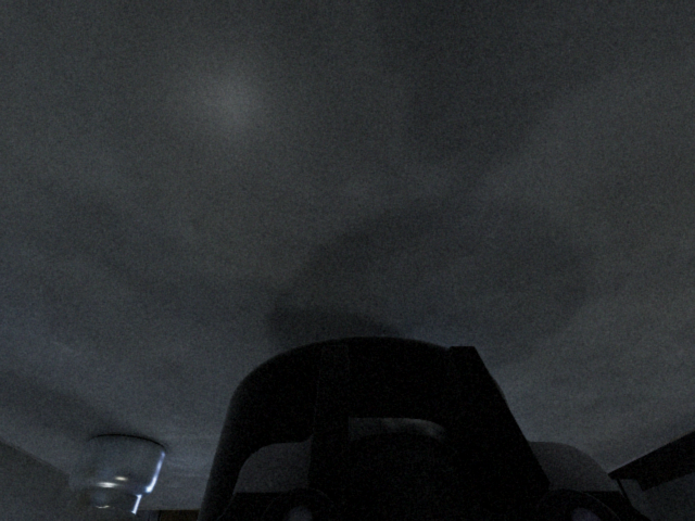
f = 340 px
For alignment with the silver container @ [109, 502], the direction of travel is left.
In image space, the end effector points at the small round container @ [109, 461] after moving down.
To reach the small round container @ [109, 461], the hand has to go left.
From the viewpoint of this photo, the small round container @ [109, 461] is 34.2 centimeters away.
